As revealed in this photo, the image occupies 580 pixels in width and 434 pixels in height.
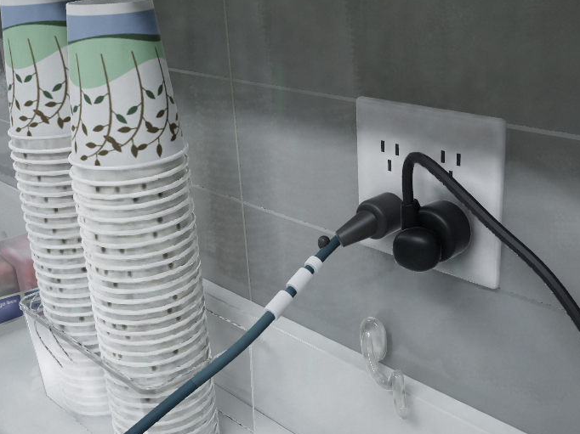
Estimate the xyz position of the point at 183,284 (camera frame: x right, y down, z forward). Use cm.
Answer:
(-8.3, 5.2, 58.3)

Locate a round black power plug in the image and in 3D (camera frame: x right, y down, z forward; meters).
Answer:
(432,233), at (0.088, 0.010, 0.461)

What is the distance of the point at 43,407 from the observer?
2.407ft

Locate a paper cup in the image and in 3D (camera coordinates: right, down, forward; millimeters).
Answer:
[141,102], at (-105, -81, 526)

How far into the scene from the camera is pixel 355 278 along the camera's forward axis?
576 millimetres

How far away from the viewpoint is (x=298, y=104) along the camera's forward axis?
0.565 meters

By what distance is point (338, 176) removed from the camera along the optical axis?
55.7cm

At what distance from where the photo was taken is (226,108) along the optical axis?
63.3 centimetres

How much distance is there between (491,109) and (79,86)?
282mm

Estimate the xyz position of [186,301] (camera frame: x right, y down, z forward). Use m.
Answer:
(-0.082, 0.067, 0.591)

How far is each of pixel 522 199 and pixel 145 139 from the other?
26.2 cm

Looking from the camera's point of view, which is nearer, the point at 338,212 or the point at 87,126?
the point at 87,126

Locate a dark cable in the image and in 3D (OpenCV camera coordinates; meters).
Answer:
(227,356), at (-0.038, 0.084, 0.452)

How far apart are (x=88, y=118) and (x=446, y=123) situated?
0.248m

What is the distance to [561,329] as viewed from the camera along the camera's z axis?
452mm

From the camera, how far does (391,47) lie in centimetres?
48.3

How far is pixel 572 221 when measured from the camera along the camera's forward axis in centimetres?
42.4

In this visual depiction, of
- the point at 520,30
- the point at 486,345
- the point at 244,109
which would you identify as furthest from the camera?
the point at 244,109

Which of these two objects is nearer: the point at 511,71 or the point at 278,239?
the point at 511,71

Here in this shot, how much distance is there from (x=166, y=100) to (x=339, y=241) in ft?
0.540
